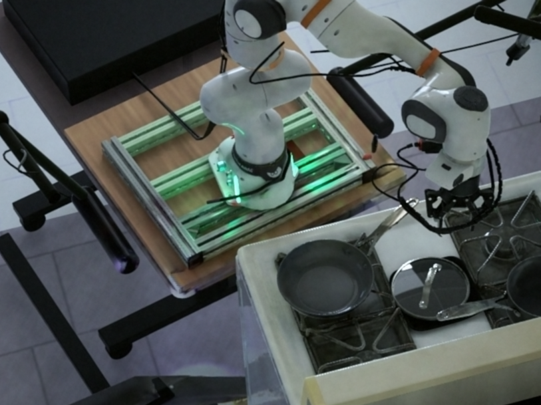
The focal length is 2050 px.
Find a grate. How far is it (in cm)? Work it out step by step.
Location: (492, 254)
Edges: (463, 261), (501, 243)
Apparent size = √((501 − 463)² + (261 − 243)²) = 42 px
Physical size ≈ 9.2 cm
Depth = focal length × physical size / apparent size = 2050 × 9.2 / 42 = 449.0 cm
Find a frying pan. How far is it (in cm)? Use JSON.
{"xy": [305, 285], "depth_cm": 442.4}
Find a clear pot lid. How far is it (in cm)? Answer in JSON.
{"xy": [430, 294], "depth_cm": 440.3}
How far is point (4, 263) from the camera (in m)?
5.733
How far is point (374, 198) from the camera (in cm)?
478.5
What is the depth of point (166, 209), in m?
4.724
